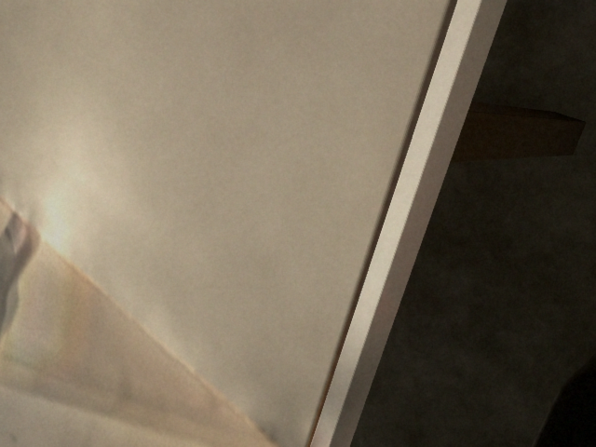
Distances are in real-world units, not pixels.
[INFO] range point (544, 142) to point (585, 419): 12.8 inches
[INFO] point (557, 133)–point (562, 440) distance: 14.7 inches
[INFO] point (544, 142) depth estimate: 32.2 inches
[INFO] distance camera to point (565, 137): 34.9 inches
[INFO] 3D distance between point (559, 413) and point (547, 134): 12.9 inches
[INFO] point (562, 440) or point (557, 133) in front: Point (562, 440)
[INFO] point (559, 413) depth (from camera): 29.1 inches
